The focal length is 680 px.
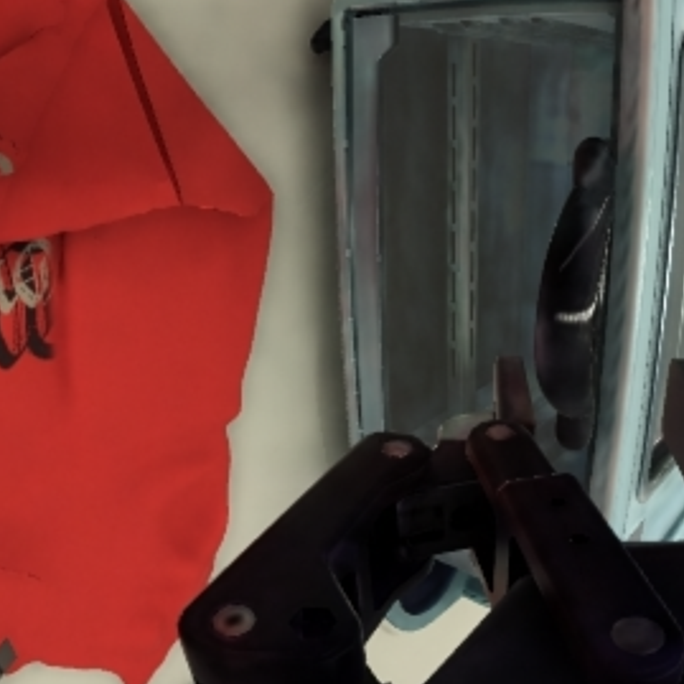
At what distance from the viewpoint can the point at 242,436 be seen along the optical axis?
395mm

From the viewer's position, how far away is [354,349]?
1.268 ft

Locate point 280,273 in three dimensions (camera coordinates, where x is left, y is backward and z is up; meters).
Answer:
(0.035, -0.390, 0.039)

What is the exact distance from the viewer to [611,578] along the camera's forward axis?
0.241 ft

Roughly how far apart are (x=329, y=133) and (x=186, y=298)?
0.439 feet

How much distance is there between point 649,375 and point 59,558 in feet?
0.96

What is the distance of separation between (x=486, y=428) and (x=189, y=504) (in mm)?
281

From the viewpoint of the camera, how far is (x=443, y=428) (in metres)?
0.13

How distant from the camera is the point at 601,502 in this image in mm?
294

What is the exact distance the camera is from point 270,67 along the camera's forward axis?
1.145 feet

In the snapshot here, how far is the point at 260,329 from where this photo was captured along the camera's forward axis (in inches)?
15.29

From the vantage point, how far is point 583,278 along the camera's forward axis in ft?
0.78

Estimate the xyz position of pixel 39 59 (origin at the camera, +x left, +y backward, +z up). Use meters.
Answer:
(0.128, -0.248, 0.113)

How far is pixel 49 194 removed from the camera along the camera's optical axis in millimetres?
260

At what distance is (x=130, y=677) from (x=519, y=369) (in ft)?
1.07

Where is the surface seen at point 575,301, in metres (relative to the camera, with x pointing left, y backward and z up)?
(-0.085, -0.240, 0.015)

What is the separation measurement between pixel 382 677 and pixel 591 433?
38.9 centimetres

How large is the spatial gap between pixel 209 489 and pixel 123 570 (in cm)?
6.7
